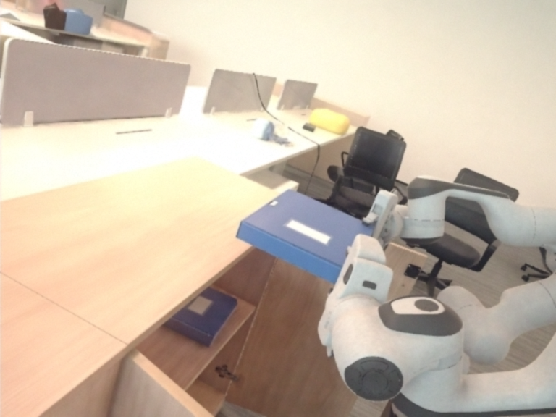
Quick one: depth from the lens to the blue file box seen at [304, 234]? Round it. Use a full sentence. The blue file box seen at [304, 234] appears at a camera distance of 88 cm.
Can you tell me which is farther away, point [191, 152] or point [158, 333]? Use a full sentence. Of point [191, 152] and point [158, 333], the more remote from the camera is point [191, 152].
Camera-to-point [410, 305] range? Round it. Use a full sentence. Looking through the camera, point [410, 305] is about 60 cm away.
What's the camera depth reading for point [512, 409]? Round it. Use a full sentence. Point [512, 409] appears at a camera distance of 60 cm.
